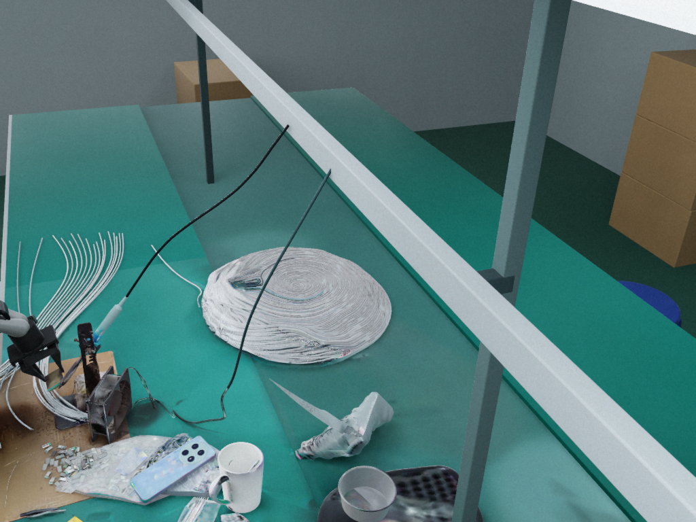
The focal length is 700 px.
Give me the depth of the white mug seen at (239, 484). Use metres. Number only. 1.29
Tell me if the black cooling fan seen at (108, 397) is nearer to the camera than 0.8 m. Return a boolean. false
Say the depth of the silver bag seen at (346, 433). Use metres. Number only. 1.42
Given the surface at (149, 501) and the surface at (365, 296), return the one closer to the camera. surface at (149, 501)
